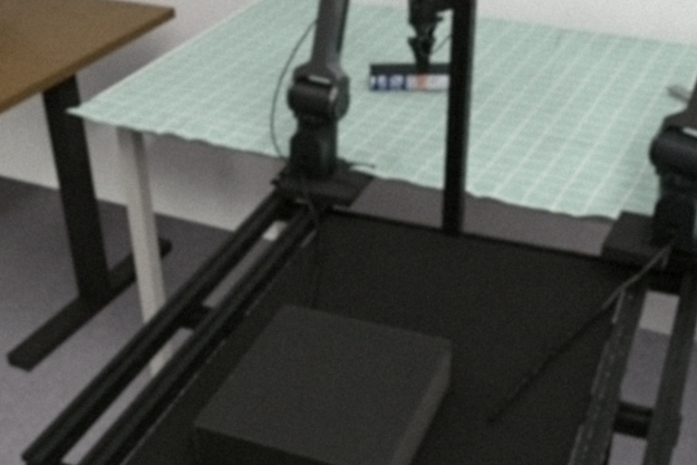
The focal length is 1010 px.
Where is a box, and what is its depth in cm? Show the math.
Location: (305, 410)
Endpoints: (229, 376), (424, 434)
Apparent size = √((424 - 229)² + (434 - 376)²) = 203 px
True size ≈ 24.3 cm
Depth = focal length · true size / apparent size = 1010 · 24.3 / 203 = 120.9 cm
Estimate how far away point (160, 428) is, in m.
1.254
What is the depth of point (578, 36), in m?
2.241
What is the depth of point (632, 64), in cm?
208.9
